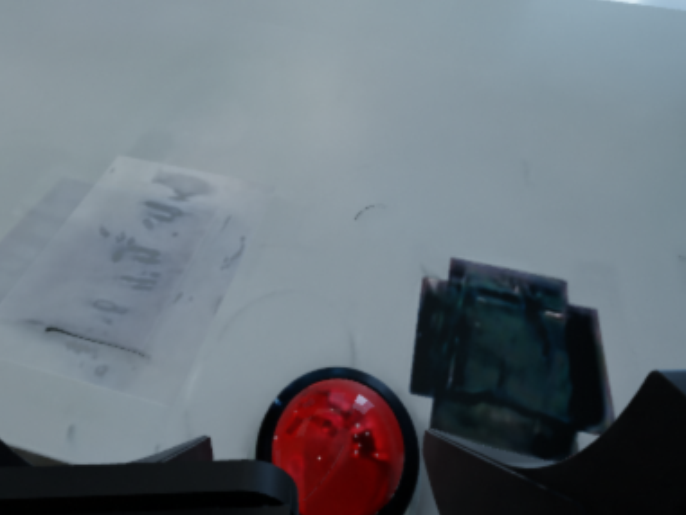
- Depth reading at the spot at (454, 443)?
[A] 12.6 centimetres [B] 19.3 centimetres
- [A] 12.6 centimetres
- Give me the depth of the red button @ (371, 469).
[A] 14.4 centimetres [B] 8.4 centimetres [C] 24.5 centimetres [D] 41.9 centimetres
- [C] 24.5 centimetres
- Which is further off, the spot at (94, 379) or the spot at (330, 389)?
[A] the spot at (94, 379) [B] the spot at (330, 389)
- [A] the spot at (94, 379)
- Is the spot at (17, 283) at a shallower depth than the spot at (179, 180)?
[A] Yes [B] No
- [A] Yes
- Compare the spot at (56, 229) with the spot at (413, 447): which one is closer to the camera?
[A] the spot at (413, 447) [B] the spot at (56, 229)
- [A] the spot at (413, 447)
